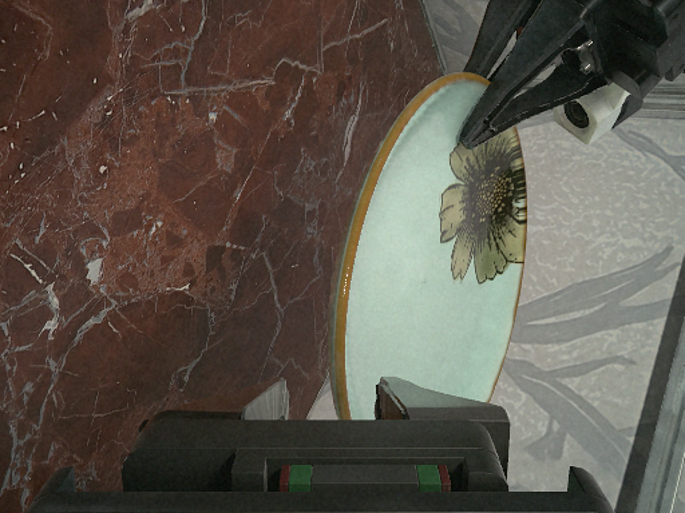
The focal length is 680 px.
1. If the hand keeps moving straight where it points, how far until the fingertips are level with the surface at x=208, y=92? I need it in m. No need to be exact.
0.41 m.
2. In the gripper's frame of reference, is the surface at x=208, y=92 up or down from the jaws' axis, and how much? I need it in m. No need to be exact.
Up: 0.08 m.
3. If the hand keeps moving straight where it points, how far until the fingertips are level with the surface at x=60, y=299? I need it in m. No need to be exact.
0.28 m.
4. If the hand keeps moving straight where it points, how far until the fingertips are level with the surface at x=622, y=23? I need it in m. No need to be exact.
0.15 m.
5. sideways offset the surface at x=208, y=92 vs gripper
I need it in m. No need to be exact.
Left: 0.11 m.
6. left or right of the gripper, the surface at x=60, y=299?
Left.
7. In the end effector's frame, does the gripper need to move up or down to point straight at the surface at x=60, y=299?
Down.
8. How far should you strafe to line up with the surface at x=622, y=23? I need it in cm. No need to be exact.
Right: 14 cm.
